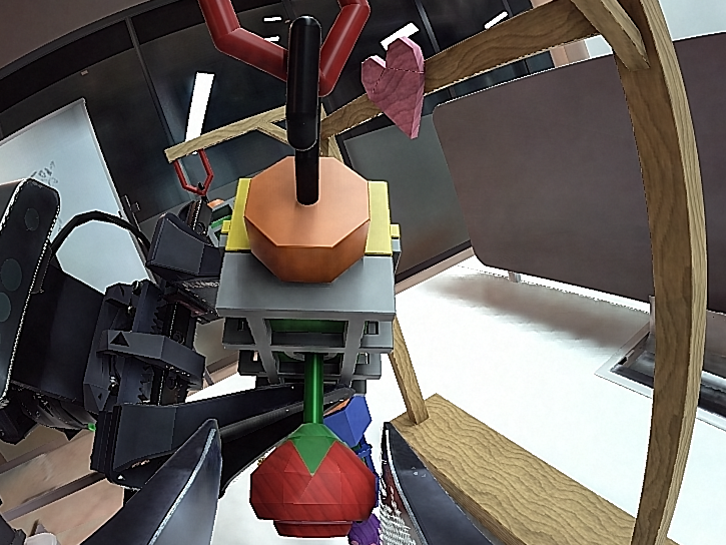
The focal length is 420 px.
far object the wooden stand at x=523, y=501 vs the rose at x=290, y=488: wooden stand
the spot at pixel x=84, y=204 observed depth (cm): 122.0
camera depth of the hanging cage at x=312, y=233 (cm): 7.9
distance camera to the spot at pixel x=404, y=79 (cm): 20.5
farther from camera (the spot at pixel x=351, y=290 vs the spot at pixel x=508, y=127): spot at pixel x=508, y=127
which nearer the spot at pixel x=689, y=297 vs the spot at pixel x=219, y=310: spot at pixel x=219, y=310
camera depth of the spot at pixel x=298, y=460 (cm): 8.7
